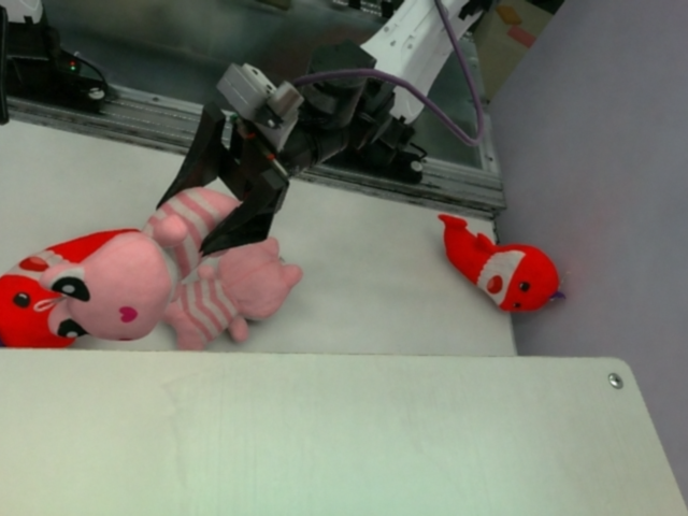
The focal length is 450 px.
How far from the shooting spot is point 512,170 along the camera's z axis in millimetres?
976

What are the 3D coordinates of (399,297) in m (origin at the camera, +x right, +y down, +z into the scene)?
(0.093, 0.066, 0.775)

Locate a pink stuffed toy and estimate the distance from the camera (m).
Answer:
(111, 305), 0.362 m

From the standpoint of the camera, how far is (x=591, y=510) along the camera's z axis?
1.035ft

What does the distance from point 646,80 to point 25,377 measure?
32.64 inches

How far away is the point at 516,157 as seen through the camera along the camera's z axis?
0.969 m

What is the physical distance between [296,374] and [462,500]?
13.1cm

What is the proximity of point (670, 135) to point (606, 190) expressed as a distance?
0.365ft

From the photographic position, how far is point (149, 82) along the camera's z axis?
83.6cm

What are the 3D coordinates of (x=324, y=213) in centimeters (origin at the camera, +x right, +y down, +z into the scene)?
(-3.7, -8.0, 81.4)

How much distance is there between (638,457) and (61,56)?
100.6 cm

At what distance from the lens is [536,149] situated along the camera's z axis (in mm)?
907

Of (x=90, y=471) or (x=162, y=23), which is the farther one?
(x=162, y=23)

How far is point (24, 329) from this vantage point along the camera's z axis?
0.495 metres

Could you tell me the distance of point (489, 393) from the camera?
0.335 meters

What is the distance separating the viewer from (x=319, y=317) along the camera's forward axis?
0.711 metres

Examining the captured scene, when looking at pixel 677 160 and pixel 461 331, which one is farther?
pixel 461 331

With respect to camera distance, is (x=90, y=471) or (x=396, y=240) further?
(x=396, y=240)

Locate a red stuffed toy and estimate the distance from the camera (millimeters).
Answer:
[505, 277], 758 millimeters
